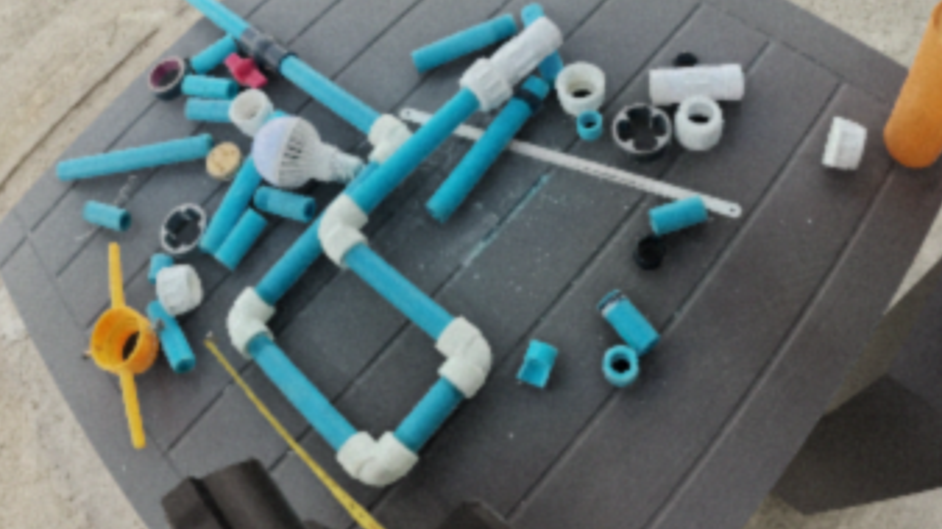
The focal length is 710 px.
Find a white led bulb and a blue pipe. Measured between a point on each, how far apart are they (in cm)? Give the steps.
White led bulb: pixel (294, 151), depth ≈ 57.2 cm
Blue pipe: pixel (441, 199), depth ≈ 57.1 cm
Gap across the image ≈ 13.1 cm
Depth gap = 57.2 - 57.1 = 0.1 cm
Straight-line distance = √(gap across the image² + depth gap²) = √(13.1² + 0.1²) = 13.1 cm
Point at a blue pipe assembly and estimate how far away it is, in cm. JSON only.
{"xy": [508, 68], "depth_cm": 59.2}
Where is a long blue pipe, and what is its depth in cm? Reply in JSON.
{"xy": [163, 154], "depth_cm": 63.4}
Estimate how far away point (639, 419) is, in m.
0.488
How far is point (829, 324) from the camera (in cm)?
50.3
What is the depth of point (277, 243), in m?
0.593
